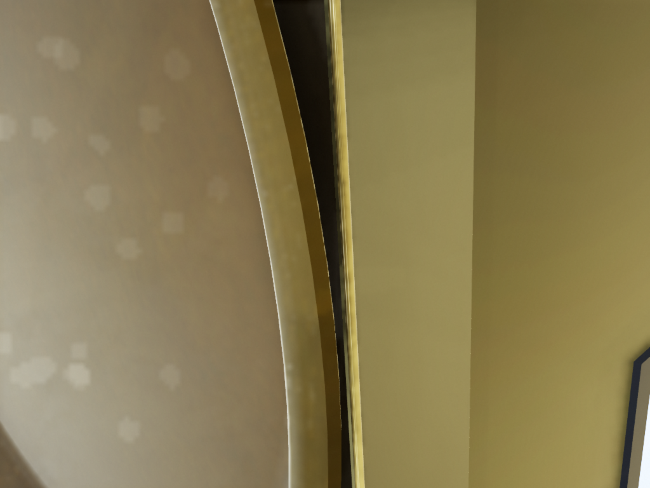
From the look of it, the surface at (122, 33) is 15.1 cm from the camera.
The distance from the camera to the surface at (53, 147) is 19.4 cm.
From the lens, the surface at (132, 252) is about 17.9 cm away.
Measured from the camera, the surface at (21, 61) is 19.2 cm away.
The distance separating the surface at (391, 64) and the surface at (53, 147) is roughly 10.7 cm.
The direct distance between the surface at (122, 33) and the surface at (132, 252) works out to 5.3 cm.
